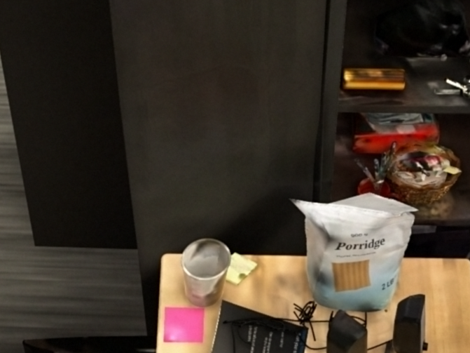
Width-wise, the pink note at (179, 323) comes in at 0.07 metres.
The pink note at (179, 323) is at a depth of 2.56 metres.
